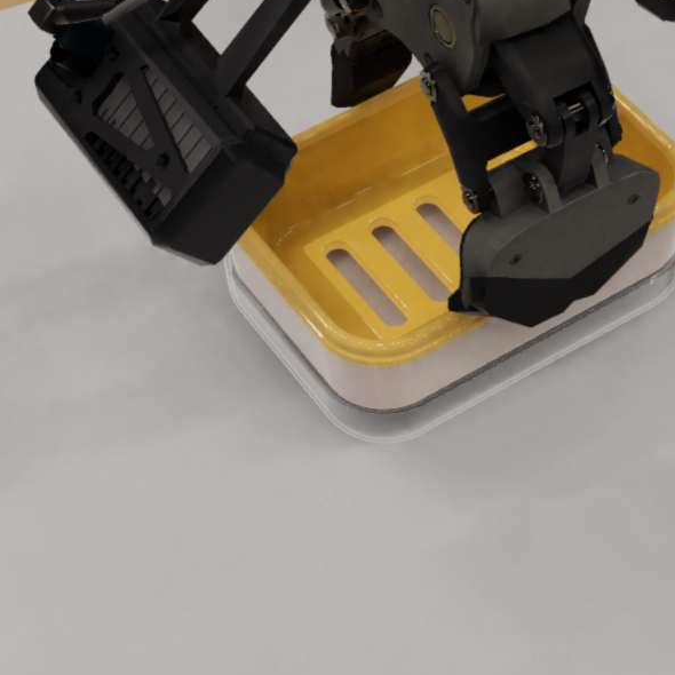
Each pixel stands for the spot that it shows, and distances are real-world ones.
Measured point to point, the spot at pixel (670, 573) and the spot at pixel (356, 475) are 10 cm apart.
The distance between the camera and the spot at pixel (670, 573) comes out to 59 cm.
A straight line from the spot at pixel (481, 445) to the spot at pixel (271, 673) would be 10 cm long.
Relative to the camera, the spot at pixel (255, 673) sits at a depth of 58 cm.
The distance from the camera to the spot at pixel (77, 127) is 51 cm.
The spot at pixel (481, 445) appears at a camera distance of 62 cm.
Between the spot at pixel (356, 475) and the spot at pixel (502, 8), the nearer to the camera turns out to be the spot at pixel (502, 8).
